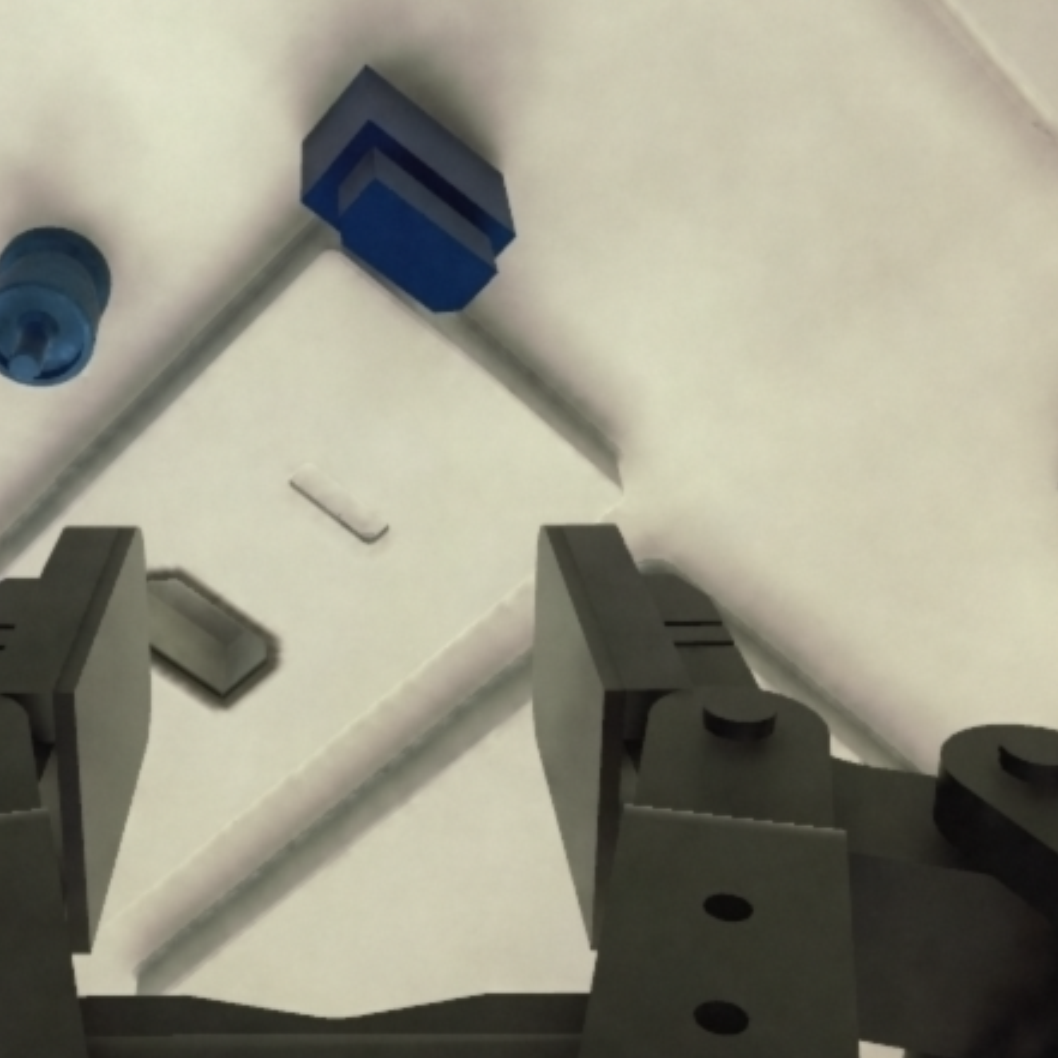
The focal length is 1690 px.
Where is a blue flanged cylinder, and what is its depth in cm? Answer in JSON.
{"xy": [15, 329], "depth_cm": 19.2}
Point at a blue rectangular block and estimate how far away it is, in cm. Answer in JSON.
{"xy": [397, 197], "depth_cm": 17.1}
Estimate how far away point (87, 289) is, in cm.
19.3
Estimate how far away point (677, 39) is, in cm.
18.8
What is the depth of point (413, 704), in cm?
23.9
